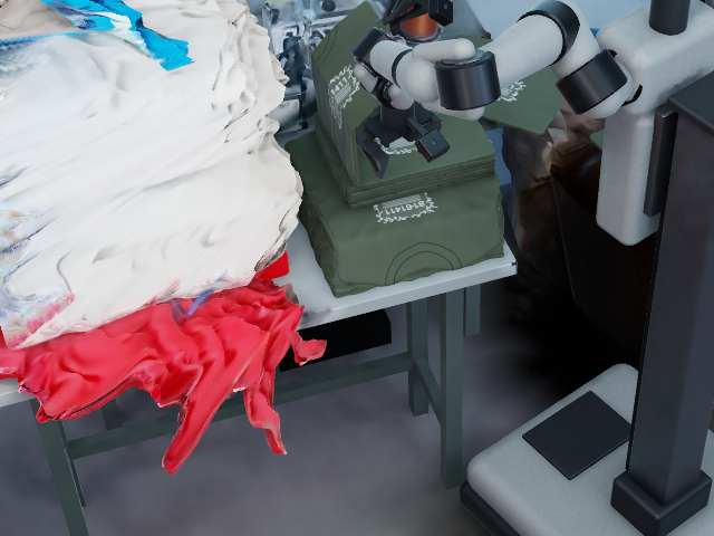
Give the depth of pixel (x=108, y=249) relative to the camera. Depth: 258 cm.
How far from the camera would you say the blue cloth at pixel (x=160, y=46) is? Estimated at 243 cm.
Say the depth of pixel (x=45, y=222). Roughly 251 cm from the viewpoint.
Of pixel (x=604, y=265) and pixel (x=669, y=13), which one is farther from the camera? Probably pixel (x=604, y=265).
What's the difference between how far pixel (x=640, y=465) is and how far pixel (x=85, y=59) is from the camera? About 54 cm.
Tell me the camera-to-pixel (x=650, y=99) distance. The camera is 237 cm from pixel (x=650, y=99).
